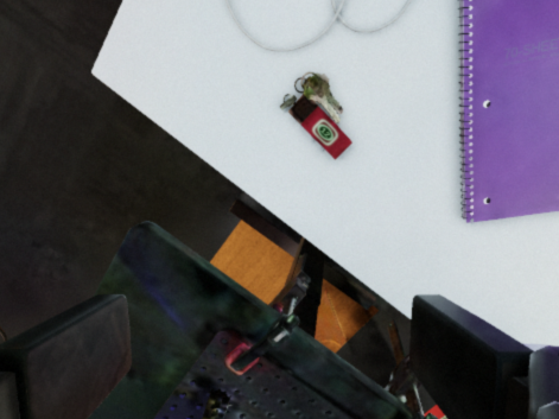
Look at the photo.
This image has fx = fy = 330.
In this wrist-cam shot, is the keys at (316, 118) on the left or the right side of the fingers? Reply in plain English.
With the gripper as reference, the keys sit to the right.
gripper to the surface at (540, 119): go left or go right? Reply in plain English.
From the hand's current position, the surface at (540, 119) is to the right.
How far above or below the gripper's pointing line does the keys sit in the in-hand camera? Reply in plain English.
Viewed through the wrist-mounted camera, the keys are displaced vertically from the gripper's boresight by 13.9 cm up.
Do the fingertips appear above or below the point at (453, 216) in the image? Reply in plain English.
In the image, the fingertips are below the point at (453, 216).
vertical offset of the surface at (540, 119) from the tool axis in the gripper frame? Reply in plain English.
In end-effector coordinates, the vertical delta from the gripper's pointing axis to the surface at (540, 119) is 12.8 cm up.
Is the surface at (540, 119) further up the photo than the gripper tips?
Yes.
